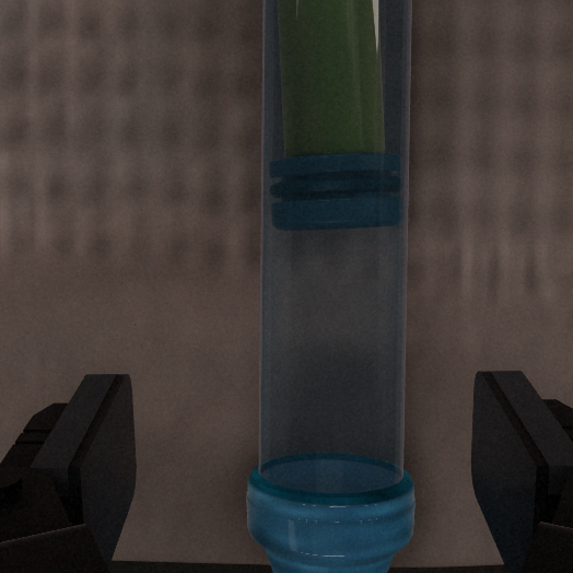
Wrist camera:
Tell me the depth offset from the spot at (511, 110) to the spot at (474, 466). -0.034 m.
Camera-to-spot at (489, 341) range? Looks like 0.195 m.
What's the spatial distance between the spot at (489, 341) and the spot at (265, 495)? About 0.058 m.
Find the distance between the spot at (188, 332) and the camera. About 0.196 m.
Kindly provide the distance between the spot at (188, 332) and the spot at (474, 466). Looks like 0.068 m.
